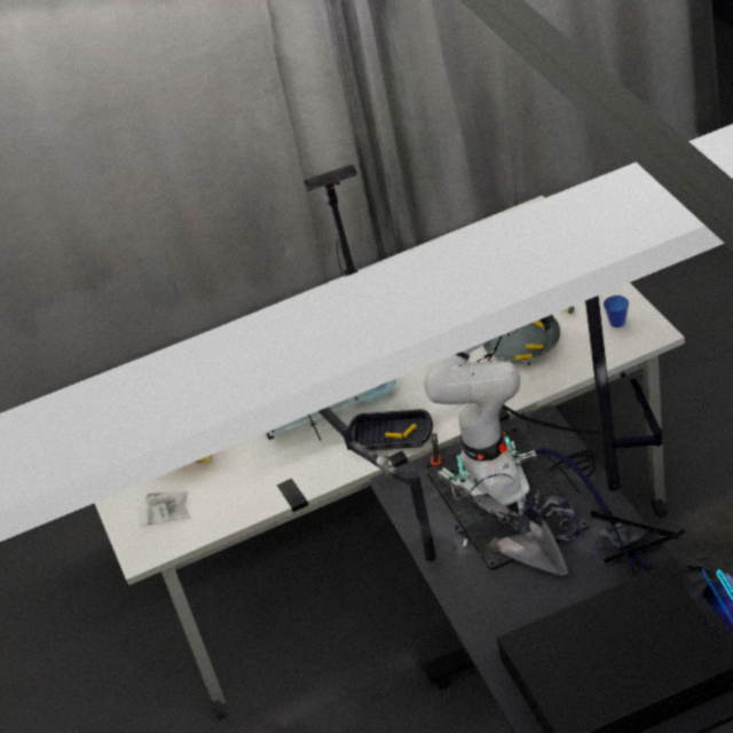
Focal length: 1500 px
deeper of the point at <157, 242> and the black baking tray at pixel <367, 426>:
point at <157, 242>
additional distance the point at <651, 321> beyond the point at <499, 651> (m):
0.93
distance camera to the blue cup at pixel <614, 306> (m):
4.71
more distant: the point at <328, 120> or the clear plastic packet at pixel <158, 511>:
point at <328, 120>
